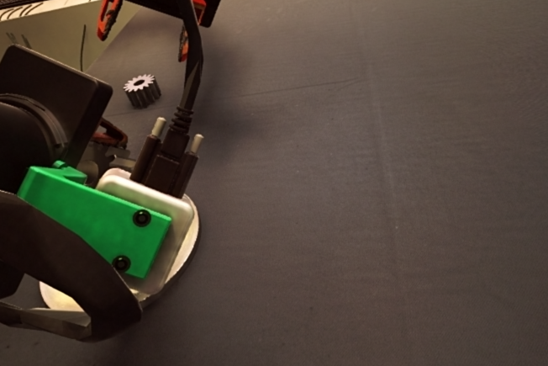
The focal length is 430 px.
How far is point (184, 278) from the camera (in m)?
0.336
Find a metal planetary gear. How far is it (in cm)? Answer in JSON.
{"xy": [139, 90], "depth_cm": 55.8}
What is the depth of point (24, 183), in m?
0.162
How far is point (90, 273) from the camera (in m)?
0.118
